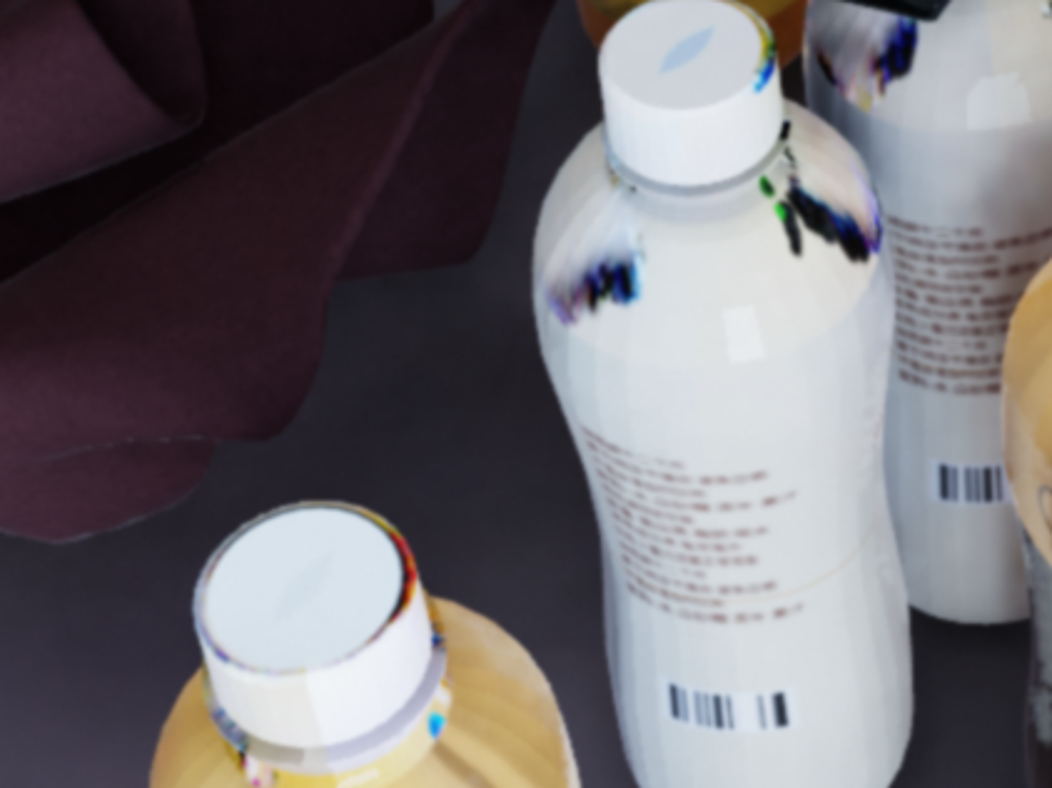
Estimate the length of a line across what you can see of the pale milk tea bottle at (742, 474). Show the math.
Real span ≈ 5.5 cm
Opposite edges: (590, 492), (882, 459)
Span in the image = √((882 − 590)² + (492 − 459)²) = 294 px
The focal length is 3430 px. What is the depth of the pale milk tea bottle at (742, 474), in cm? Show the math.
Depth = focal length × real span ÷ span in the image = 3430 × 5.5 ÷ 294 = 64.2 cm
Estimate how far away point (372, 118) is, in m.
0.712
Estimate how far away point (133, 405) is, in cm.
68.7
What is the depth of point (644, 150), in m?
0.588
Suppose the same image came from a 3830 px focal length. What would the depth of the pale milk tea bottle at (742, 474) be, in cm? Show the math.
Depth = focal length × real span ÷ span in the image = 3830 × 5.5 ÷ 294 = 71.6 cm
